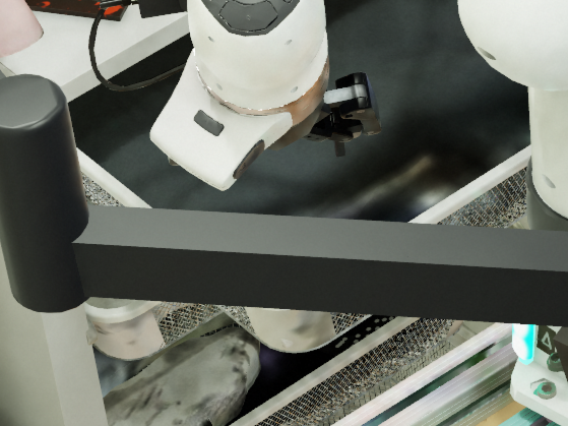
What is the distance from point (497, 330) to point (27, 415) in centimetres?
63.2

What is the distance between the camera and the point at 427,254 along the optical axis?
116.9 cm

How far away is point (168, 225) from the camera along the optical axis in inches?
47.11

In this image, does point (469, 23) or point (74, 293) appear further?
point (469, 23)

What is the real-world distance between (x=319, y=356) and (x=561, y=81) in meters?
1.077

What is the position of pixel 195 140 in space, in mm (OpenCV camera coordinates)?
(-58, -48, 2068)

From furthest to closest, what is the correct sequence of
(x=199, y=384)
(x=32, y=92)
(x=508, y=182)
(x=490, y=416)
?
(x=199, y=384)
(x=508, y=182)
(x=490, y=416)
(x=32, y=92)

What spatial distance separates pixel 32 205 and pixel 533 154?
0.817m

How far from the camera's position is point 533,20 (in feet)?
5.763

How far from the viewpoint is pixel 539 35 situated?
175.9 centimetres

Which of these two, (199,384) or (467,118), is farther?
(199,384)

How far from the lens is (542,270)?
1.157 m

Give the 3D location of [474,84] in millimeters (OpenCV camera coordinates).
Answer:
(150, -101, 2479)

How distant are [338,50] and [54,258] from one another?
1346mm

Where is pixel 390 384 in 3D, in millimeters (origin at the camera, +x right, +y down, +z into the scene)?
(106, 170, 3112)

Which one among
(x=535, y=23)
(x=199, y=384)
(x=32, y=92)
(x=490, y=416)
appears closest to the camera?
(x=32, y=92)

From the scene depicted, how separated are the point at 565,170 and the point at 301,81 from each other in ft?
0.677

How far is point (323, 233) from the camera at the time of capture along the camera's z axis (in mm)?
1184

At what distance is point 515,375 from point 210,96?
271 mm

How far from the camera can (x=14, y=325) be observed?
2.535m

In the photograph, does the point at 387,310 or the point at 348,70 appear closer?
the point at 387,310

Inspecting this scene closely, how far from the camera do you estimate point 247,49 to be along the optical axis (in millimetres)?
1954

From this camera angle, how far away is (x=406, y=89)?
2478mm
